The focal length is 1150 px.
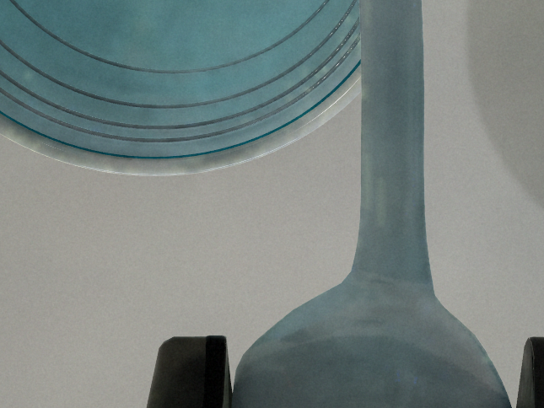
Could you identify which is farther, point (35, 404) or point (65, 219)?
point (35, 404)

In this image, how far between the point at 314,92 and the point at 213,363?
101 mm

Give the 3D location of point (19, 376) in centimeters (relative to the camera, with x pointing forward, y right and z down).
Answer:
(39.8, -8.6, 5.9)

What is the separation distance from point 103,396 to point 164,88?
0.197m

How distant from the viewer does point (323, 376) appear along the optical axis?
118 millimetres

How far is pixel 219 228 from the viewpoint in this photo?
1.186 feet

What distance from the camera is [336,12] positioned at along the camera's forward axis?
8.60 inches

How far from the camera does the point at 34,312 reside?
383 millimetres

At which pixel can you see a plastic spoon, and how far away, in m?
[352,405], 0.116 m

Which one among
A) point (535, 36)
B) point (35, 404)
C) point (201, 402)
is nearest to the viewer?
point (201, 402)

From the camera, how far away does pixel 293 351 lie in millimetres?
122

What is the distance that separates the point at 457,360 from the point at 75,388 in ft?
0.970

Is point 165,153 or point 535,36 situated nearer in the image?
point 165,153

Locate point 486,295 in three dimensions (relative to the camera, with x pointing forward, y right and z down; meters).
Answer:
(0.370, 0.070, 0.030)

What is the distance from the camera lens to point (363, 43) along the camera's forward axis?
142mm

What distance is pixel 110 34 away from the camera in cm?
24.1

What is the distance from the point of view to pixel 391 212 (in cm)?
13.3

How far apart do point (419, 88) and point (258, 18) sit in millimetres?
107
